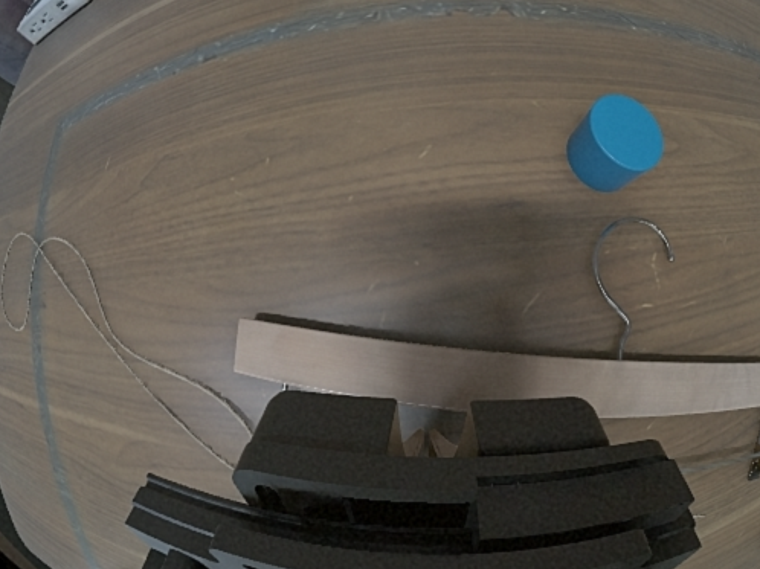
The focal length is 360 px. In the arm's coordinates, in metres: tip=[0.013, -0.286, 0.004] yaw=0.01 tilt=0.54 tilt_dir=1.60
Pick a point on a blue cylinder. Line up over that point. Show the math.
Blue cylinder: pixel (629, 141)
Where the gripper would land: (426, 433)
Offset right in the picture ≈ 0.086 m
Offset up in the picture ≈ 0.133 m
Picture right, in the arm's axes = (cos(yaw), sin(yaw)) = (cos(0.01), sin(0.01)) = (1.000, 0.010)
Picture up, in the arm's axes = (-sin(yaw), cos(yaw)) = (-0.010, 1.000)
Move = offset right × picture right + offset up × picture up = 0.086 × (1.000, 0.010) + 0.133 × (-0.010, 1.000) = (0.085, 0.134) m
Target = tip + move = (0.013, -0.286) + (0.085, 0.134) = (0.098, -0.152) m
Length of the move = √(0.085² + 0.134²) = 0.159 m
Already lined up (within 0.02 m)? 0.159 ≥ 0.02, so no
